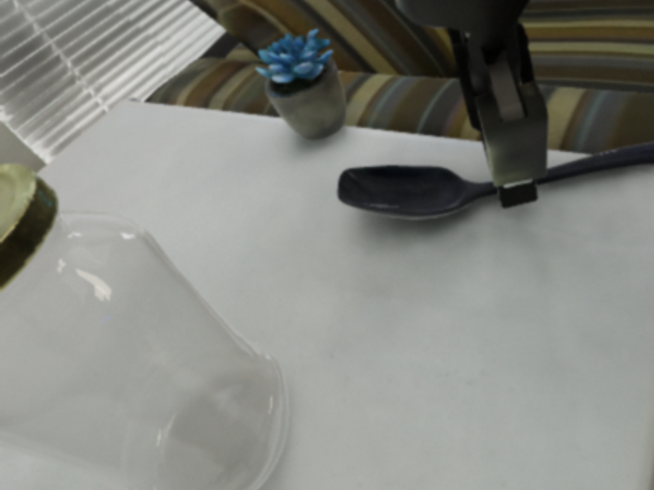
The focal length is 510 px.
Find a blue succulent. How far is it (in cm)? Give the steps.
Position in the image: (313, 113)
Endpoints: (285, 36), (323, 138)
Apparent size = √((323 - 285)² + (138 - 36)²) = 109 px
True size ≈ 8.5 cm
Distance = focal length · true size / apparent size = 510 · 8.5 / 109 = 39.8 cm
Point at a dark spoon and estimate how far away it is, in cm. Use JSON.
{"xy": [399, 184], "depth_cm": 34.8}
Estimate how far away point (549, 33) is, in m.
0.865
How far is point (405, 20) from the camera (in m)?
0.753
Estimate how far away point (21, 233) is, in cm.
14.9
